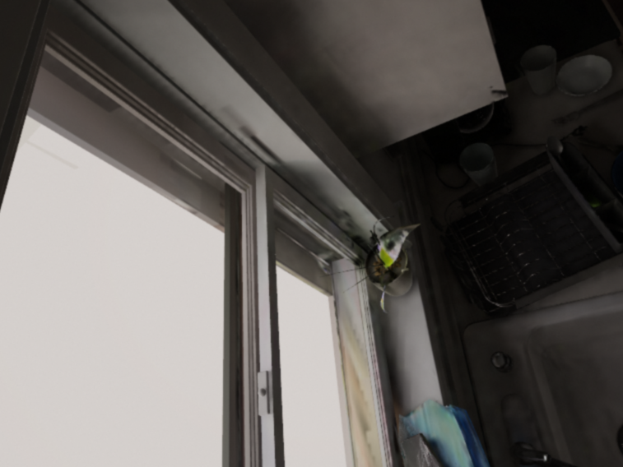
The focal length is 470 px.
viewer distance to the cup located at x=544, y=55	1331mm.
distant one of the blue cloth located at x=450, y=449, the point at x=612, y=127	The point at x=612, y=127.
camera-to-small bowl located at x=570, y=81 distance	1354mm.
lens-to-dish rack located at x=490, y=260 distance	1256mm.
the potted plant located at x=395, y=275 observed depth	1003mm.
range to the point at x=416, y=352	1019mm.
